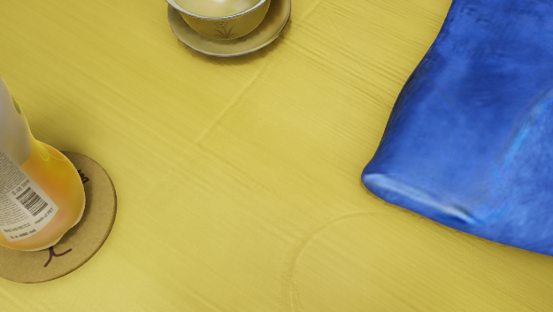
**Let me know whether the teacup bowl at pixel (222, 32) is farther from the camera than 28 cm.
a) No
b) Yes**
b

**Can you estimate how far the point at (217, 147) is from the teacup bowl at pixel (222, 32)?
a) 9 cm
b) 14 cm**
a

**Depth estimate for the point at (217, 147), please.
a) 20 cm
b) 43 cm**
b

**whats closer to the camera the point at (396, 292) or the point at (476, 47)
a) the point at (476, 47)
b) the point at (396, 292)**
b

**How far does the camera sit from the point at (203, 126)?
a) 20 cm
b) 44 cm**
b

